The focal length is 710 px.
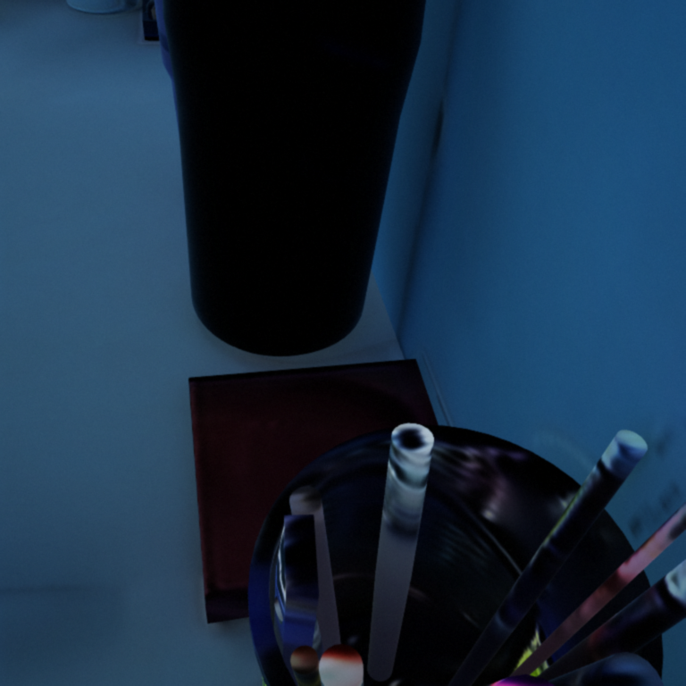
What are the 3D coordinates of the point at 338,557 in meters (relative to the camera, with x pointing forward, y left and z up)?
(0.212, 0.001, -0.064)

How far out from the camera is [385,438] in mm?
182

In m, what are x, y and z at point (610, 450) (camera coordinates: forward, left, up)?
(0.152, -0.057, -0.023)

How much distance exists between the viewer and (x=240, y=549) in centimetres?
24.7

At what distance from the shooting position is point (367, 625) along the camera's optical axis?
0.245 m

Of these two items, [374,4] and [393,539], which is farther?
[374,4]

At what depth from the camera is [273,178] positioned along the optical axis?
10.43 inches

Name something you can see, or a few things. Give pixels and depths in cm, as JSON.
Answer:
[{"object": "black bottle", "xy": [309, 94], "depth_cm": 24.1}, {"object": "pen", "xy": [391, 588], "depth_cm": 20.0}]

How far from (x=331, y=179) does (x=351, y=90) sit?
3.6 cm

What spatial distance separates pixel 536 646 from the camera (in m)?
0.209

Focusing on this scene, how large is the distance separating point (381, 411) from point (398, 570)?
0.108 meters

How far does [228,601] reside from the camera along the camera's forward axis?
235mm

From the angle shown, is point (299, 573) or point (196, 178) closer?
point (299, 573)

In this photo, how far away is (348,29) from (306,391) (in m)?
0.143

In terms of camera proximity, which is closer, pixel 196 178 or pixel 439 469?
pixel 439 469

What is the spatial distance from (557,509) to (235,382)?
0.160 m

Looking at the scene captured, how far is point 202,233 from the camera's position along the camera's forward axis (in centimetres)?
30.0

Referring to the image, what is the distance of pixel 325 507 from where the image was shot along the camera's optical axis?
7.33 inches
